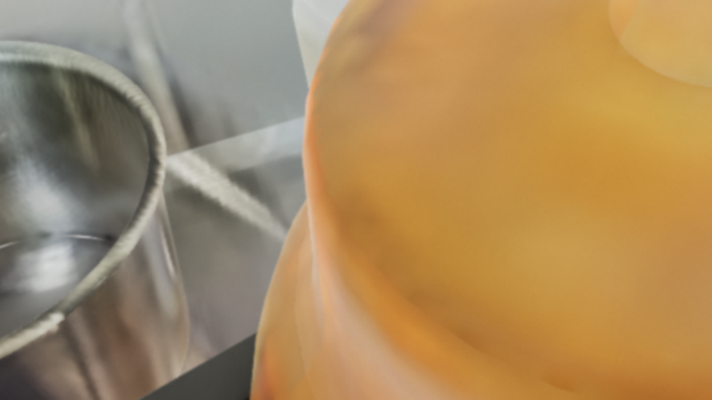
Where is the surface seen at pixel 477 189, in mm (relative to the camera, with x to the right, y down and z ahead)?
(7, -1, 58)

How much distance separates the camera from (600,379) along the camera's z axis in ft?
0.166

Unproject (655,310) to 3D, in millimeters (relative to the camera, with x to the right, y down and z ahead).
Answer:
(15, 6, 51)

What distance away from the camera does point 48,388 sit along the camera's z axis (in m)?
0.355

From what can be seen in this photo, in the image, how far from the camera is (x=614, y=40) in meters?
0.060

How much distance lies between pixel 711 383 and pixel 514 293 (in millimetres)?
11

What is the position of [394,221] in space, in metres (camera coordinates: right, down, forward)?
(0.002, 0.001, 0.058)

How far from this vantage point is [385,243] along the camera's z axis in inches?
2.28

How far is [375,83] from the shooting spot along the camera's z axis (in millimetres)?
65

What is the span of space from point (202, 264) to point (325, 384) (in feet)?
1.316

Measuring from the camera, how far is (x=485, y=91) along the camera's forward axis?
2.43 inches

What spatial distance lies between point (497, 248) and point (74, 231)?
0.443 metres

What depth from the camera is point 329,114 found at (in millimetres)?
65

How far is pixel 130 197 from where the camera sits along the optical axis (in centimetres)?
44.7

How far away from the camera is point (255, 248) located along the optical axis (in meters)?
0.471
